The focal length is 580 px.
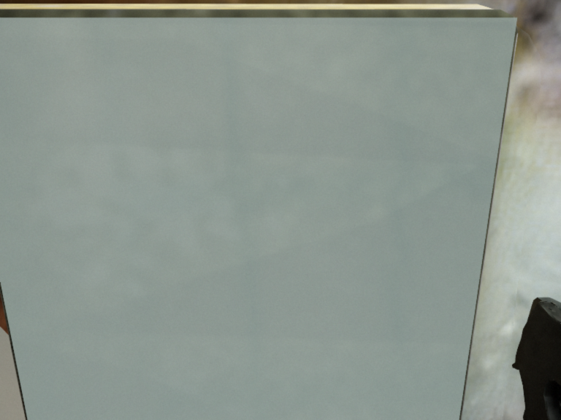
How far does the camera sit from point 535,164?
11.2 centimetres

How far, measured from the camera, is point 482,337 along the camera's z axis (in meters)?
0.126

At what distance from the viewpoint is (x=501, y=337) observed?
127 millimetres

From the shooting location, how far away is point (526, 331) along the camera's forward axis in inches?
3.80

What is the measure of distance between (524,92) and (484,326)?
51 mm

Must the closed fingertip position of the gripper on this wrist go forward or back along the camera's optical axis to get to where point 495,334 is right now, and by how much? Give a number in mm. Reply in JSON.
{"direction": "forward", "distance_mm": 28}

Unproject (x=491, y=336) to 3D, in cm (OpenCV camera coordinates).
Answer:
(4.6, 2.8, 12.6)

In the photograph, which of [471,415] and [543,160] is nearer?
[543,160]

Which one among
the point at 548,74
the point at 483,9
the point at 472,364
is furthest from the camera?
the point at 472,364

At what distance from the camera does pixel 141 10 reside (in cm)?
7.8

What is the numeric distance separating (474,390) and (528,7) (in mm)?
83

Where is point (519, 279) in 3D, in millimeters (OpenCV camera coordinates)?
(50, 15, 121)

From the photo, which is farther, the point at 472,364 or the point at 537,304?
the point at 472,364

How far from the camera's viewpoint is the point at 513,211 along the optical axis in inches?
4.55

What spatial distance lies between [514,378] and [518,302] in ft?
0.064

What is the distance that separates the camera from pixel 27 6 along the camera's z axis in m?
0.083

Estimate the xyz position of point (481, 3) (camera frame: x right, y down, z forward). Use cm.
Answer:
(3.5, -3.6, 10.0)

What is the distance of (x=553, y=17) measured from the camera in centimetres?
10.1

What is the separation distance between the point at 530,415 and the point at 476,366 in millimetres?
34

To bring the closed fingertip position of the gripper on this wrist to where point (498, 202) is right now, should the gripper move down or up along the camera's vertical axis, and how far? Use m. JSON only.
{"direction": "up", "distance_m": 0.022}

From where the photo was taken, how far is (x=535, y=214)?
4.54 inches

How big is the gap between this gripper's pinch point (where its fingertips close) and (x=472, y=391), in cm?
6.2

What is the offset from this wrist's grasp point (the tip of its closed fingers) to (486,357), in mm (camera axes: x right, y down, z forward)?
(50, 12, 30)

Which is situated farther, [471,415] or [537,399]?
[471,415]

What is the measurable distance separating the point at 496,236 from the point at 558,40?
0.039m

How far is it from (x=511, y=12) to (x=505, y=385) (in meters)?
0.081

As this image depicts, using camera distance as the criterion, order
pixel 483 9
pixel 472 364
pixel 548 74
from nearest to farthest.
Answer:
pixel 483 9, pixel 548 74, pixel 472 364
